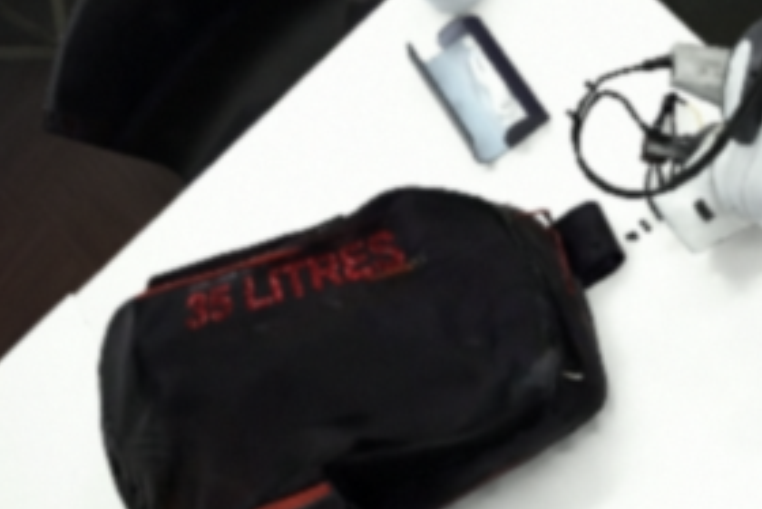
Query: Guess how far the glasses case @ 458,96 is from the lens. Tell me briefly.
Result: In this image, the depth of the glasses case @ 458,96 is roughly 1.81 m.
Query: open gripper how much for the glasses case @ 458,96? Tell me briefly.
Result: The span of the glasses case @ 458,96 from edge to edge is 0.10 m.
